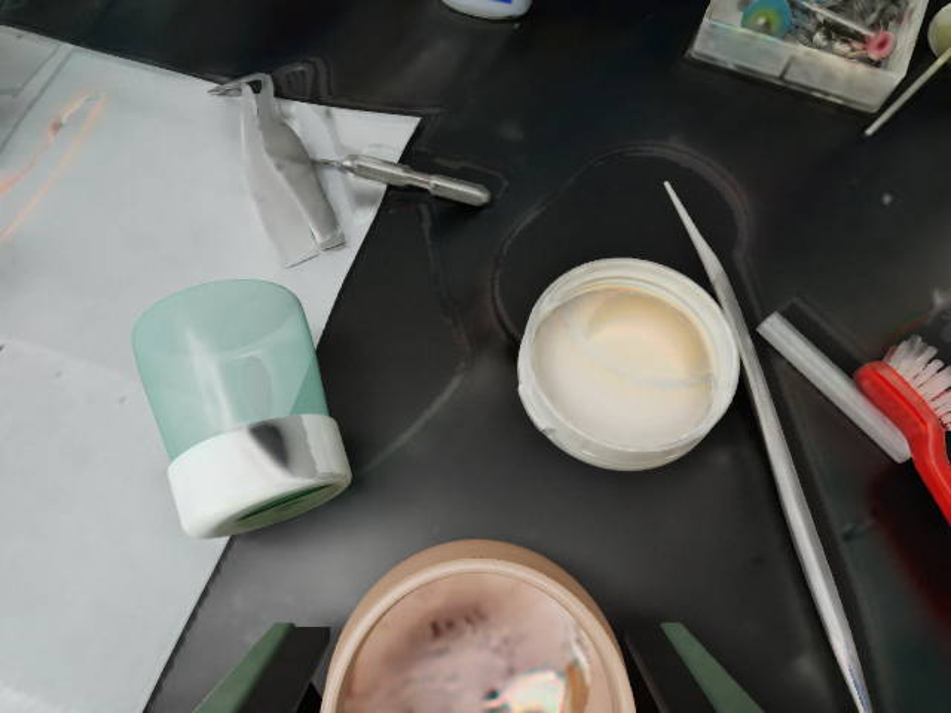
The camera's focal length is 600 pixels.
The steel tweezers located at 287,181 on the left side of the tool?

yes

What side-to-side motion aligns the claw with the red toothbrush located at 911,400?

0.110 m right

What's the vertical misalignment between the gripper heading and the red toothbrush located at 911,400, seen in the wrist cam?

0.055 m up

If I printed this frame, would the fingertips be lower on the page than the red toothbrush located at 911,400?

yes

